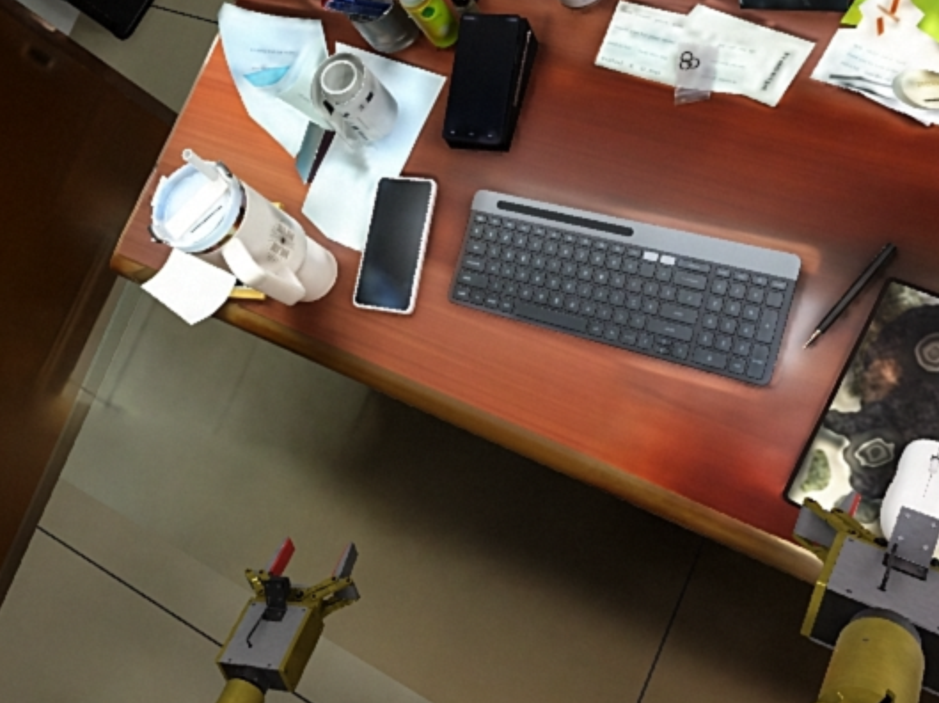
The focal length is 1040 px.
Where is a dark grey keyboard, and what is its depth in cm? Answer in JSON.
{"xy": [684, 283], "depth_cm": 108.3}
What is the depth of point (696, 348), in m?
1.066
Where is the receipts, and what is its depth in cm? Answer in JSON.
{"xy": [636, 43], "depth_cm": 119.2}
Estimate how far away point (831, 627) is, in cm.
66.0
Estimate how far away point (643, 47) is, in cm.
118.7
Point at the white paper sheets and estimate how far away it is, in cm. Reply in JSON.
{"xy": [332, 183], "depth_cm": 131.4}
